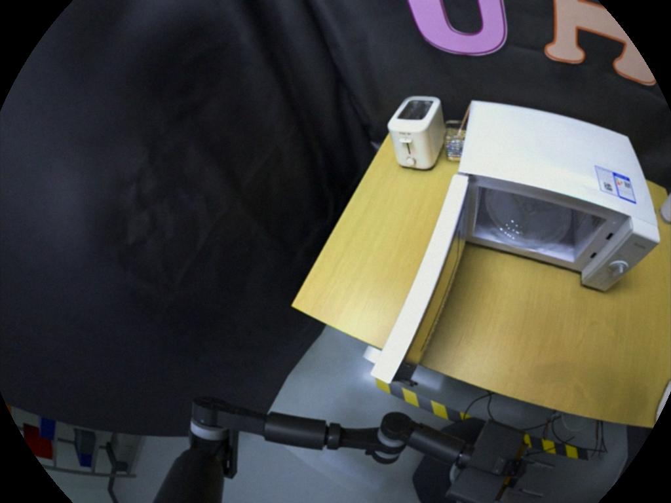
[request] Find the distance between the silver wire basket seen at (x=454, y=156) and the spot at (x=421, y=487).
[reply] Around 55.5 inches.
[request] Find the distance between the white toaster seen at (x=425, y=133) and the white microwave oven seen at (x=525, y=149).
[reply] Around 12.9 inches.
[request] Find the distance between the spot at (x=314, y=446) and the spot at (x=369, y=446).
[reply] Around 3.7 inches.
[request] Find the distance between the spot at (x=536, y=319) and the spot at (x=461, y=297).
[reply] Around 7.6 inches.
